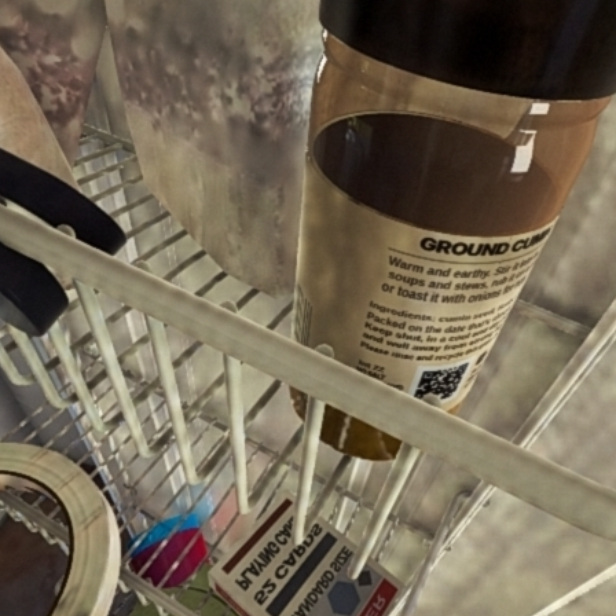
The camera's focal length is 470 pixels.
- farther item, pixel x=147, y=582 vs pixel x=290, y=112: pixel x=147, y=582
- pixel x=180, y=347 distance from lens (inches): 13.1
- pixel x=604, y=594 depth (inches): 10.2
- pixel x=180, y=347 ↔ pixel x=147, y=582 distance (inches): 6.2
